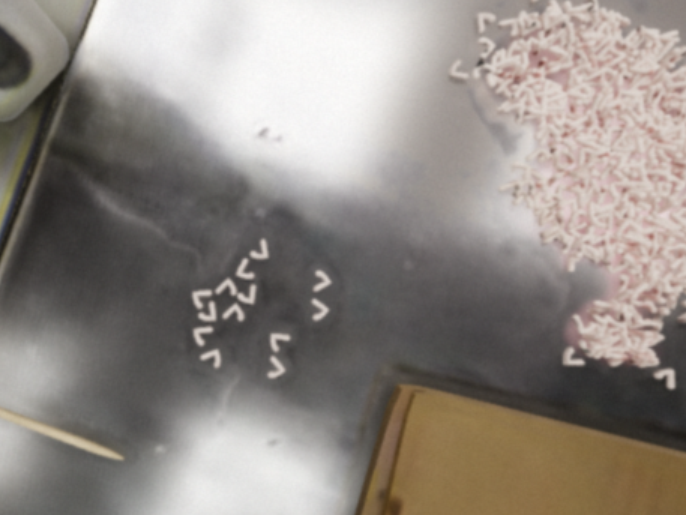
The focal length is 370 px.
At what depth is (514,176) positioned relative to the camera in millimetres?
166

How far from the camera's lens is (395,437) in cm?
14.5

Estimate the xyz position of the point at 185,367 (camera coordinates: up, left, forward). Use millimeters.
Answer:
(-43, 62, 133)

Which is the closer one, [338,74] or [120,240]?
[120,240]

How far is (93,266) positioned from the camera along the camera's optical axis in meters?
0.125

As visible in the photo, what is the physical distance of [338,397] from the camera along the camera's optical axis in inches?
5.79

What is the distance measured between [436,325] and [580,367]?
5.7 cm

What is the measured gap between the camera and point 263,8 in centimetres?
14.4

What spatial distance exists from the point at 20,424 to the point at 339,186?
15.3 cm

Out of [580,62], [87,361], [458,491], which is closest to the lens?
[87,361]

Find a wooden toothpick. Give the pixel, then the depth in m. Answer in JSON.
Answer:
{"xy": [90, 445], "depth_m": 0.121}

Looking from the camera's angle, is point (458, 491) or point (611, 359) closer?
point (458, 491)

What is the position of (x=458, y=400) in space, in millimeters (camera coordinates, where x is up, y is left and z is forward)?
(-52, -37, 148)

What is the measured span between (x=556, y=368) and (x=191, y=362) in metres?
0.141

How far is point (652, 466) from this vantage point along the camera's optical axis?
161 mm

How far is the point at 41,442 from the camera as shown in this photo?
11.9 centimetres

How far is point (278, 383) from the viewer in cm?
14.2

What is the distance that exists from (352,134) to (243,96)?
0.148 feet
